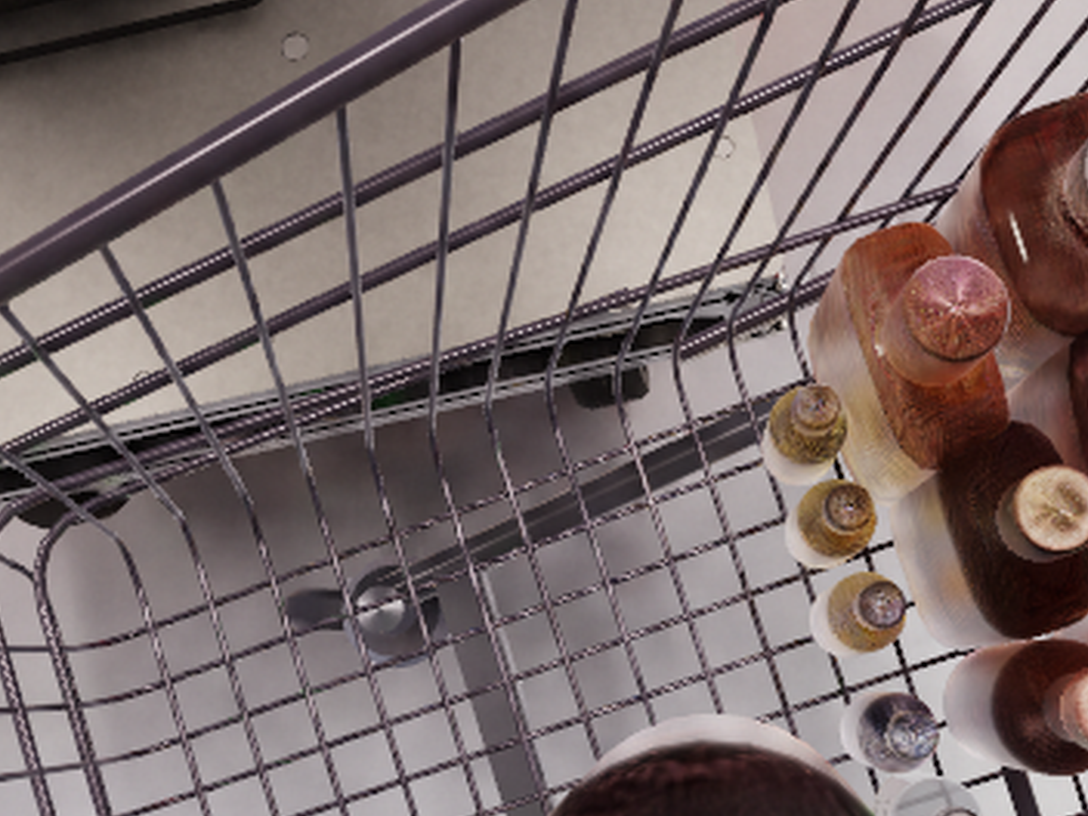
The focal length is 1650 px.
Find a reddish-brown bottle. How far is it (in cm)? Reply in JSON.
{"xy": [1064, 693], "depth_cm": 51.2}
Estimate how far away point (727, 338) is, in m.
0.675
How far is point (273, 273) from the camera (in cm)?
71.9
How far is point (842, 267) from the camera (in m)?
0.565
